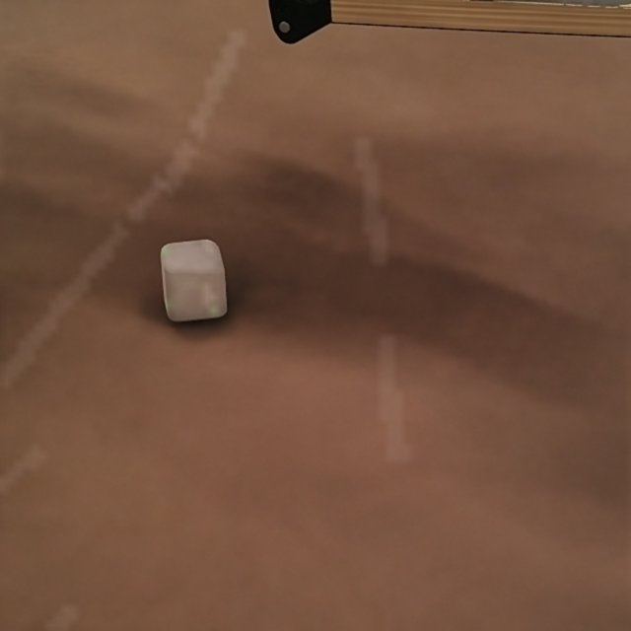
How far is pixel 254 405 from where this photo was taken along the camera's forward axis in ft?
2.720

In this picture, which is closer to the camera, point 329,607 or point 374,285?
point 329,607

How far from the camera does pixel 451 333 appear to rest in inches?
34.41

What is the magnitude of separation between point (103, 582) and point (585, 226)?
12.86 inches

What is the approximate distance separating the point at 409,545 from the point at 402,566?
1.3 cm

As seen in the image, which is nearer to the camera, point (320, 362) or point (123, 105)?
point (320, 362)

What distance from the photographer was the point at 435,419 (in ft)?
2.675

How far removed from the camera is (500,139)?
3.425 feet

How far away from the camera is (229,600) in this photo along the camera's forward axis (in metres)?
0.717

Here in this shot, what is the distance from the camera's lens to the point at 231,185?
100.8 centimetres

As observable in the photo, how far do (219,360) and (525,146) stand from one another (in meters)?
0.246

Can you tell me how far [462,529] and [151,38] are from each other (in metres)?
0.509

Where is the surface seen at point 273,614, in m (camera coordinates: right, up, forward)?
(-0.014, -0.100, 0.710)

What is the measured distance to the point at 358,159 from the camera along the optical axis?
1.029 m

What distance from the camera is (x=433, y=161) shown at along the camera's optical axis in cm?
102.4

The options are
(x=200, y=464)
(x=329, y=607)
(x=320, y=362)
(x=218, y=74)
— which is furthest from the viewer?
(x=218, y=74)

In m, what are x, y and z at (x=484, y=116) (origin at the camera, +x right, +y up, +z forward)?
(0.085, 0.100, 1.069)
